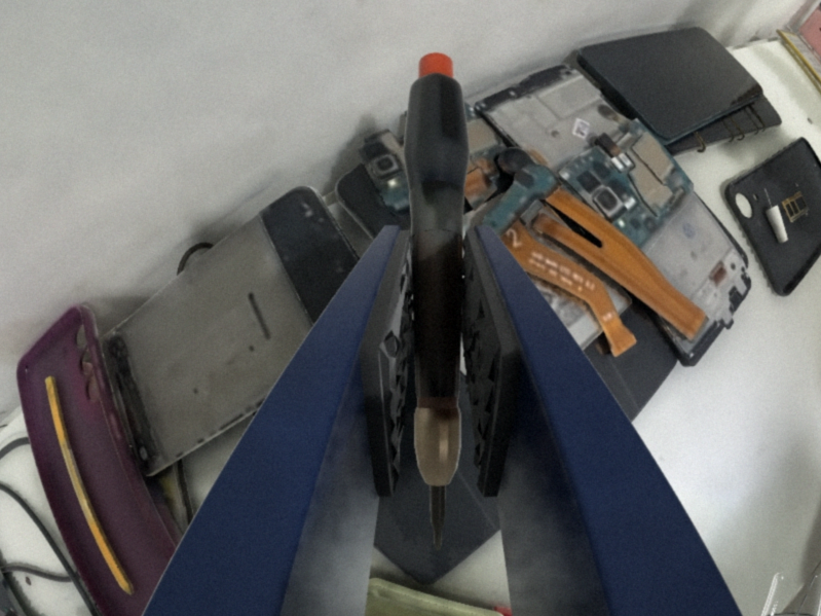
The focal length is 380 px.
Looking down from my wrist, is the dark phone @ (706, 85) off to my left? Answer yes or no.
No
sideways + vertical offset from gripper axis to the main board @ (620, 190)
Reply in plain English.
Aligning the claw with the main board @ (620, 190) in the end effector's frame takes 3.3 inches to the right and 0.5 inches up.
Along the viewing direction, how far away is the black back cover @ (787, 273)? Reply in plain English.
The camera is separated from the black back cover @ (787, 273) by 6.5 inches.
Tell me whether the hand should shift up or down, as the wrist camera sees it, to point at the dark phone @ (706, 85). Reply in plain English.
For pointing at the dark phone @ (706, 85), the required shift in the wrist image is up.
does the gripper need to shift right to line up with the black back cover @ (787, 273)
Answer yes or no.
Yes
